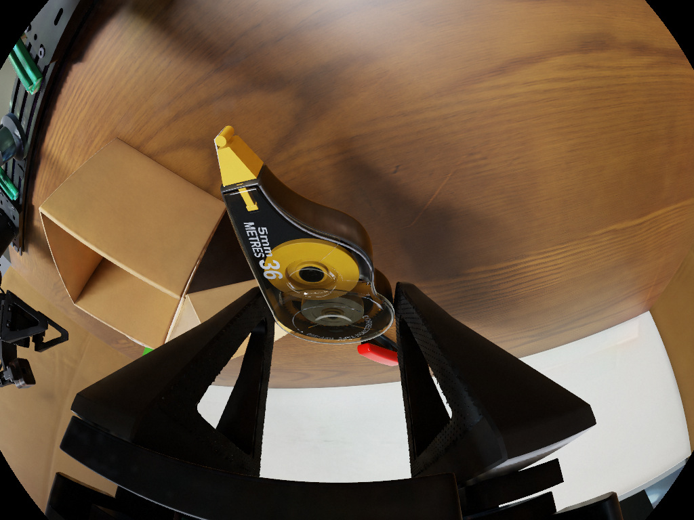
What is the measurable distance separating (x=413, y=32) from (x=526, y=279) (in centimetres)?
27.9

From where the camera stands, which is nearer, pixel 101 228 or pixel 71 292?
pixel 101 228

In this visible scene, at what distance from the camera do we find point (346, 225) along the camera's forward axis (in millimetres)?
74

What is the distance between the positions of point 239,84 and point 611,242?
0.400 metres

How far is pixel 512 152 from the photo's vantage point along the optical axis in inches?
6.50

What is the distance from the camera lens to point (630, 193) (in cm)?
16.3

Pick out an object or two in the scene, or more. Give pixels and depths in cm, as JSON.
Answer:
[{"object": "cardboard box", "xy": [150, 232], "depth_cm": 15.8}, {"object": "correction tape dispenser", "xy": [305, 280], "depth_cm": 8.1}]

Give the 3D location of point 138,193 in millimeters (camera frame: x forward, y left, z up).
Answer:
(163, 160, 51)

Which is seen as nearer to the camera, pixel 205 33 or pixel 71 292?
pixel 205 33

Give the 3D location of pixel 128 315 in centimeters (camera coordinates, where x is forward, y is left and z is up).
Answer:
(25.7, 27.1, -6.9)

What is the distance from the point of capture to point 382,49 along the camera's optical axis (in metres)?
0.125

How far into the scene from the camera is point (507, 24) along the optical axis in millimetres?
98

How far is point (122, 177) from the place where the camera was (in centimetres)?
15.6

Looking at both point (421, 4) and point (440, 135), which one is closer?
point (421, 4)

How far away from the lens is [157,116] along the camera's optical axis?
0.155 m

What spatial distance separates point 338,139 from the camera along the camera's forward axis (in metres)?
0.174

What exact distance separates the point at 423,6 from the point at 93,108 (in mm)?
267

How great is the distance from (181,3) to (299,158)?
14.6 cm
